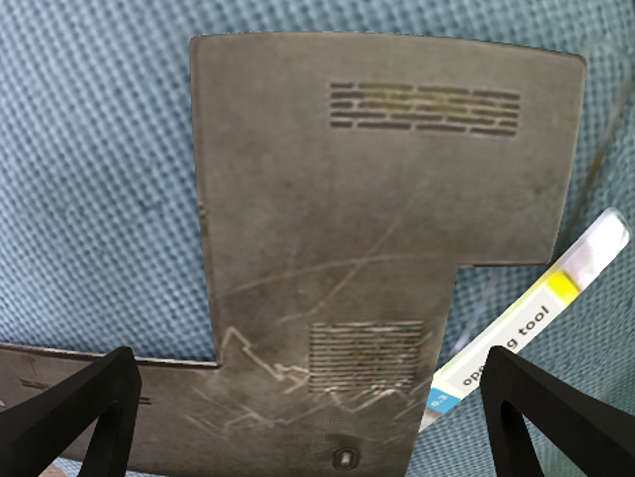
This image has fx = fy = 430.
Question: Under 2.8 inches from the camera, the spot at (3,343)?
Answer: No.

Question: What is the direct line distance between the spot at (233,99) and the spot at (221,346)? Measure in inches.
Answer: 3.1 inches.

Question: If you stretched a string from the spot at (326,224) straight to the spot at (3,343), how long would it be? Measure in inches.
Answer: 5.5 inches.

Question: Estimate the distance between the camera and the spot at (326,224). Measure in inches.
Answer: 4.6 inches.

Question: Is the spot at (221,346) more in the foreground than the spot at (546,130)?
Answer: No.

